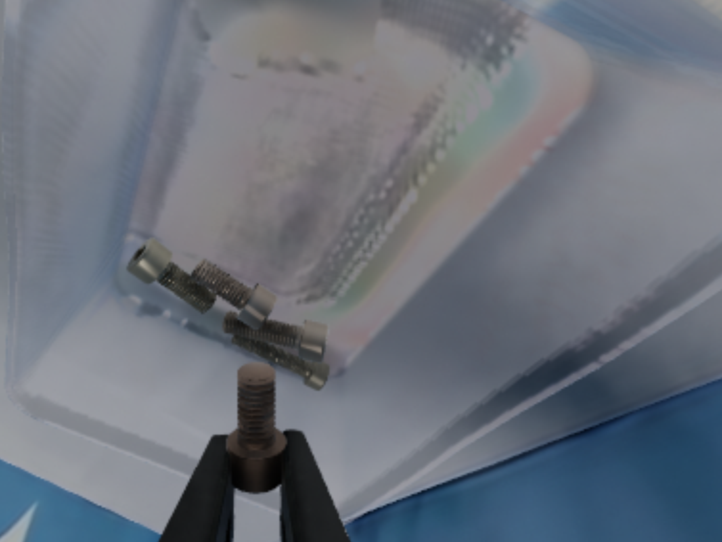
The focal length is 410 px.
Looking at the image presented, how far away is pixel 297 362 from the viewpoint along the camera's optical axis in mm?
145

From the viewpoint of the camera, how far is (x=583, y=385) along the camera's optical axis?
0.163 meters

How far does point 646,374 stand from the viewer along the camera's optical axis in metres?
0.159

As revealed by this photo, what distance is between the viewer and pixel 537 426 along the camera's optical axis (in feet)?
0.584

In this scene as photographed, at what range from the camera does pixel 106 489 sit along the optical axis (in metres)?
0.234

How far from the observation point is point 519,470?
0.194 m

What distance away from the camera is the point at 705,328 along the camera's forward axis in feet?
0.482

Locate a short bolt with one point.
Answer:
(255,311)

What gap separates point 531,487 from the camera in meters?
0.187

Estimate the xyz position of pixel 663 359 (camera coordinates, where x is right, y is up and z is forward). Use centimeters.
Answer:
(8.5, -2.6, 15.5)
